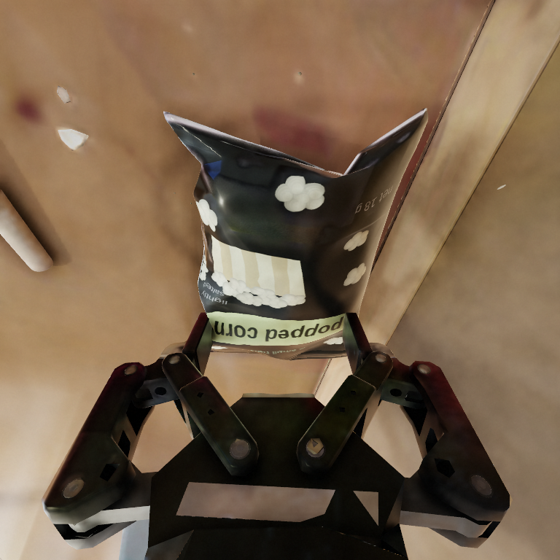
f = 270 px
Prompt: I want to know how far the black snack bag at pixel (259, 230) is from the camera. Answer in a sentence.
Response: The depth is 11.3 cm.

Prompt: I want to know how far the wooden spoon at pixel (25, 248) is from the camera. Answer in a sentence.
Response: The depth is 13.2 cm.

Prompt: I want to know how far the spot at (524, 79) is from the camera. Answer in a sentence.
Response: The depth is 12.4 cm.

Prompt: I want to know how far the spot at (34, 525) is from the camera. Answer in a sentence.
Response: The depth is 27.7 cm.

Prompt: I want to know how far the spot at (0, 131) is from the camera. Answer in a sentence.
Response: The depth is 11.5 cm.

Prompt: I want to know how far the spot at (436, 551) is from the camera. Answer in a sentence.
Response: The depth is 15.8 cm.

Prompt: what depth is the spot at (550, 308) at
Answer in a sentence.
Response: Its depth is about 11.5 cm.

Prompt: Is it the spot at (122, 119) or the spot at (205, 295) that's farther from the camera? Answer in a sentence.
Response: I'd go with the spot at (205, 295).

